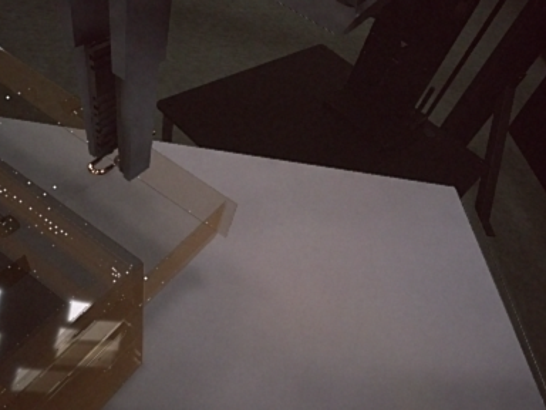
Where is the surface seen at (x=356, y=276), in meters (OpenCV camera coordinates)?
(0.059, 0.050, 0.292)

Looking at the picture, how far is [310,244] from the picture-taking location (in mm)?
300

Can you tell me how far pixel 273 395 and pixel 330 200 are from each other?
0.516 ft

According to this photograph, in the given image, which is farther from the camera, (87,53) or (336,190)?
(336,190)

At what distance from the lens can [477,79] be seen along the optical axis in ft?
4.126

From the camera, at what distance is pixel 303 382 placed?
0.776 ft

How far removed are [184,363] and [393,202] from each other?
212mm

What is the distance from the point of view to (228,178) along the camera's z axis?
0.321m

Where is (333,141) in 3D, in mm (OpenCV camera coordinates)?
(118, -123, 808)

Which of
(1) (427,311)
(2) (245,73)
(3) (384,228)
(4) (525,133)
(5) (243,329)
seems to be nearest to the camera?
(5) (243,329)

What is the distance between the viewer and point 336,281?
0.936 ft

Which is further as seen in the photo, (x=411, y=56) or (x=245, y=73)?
(x=245, y=73)

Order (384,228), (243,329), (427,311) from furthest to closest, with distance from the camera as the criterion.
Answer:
(384,228), (427,311), (243,329)

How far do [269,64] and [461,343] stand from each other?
774 millimetres

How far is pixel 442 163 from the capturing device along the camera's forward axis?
33.55 inches

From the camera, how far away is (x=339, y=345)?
256 mm

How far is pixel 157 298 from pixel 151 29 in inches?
6.35

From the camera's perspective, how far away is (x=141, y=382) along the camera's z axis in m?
0.217

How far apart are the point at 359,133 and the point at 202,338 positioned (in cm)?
67.4

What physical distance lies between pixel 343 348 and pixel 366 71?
699 millimetres

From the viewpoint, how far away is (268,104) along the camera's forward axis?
0.831 meters

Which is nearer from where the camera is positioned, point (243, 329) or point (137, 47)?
point (137, 47)

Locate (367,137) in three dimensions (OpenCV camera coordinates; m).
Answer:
(0.189, -0.135, 0.829)
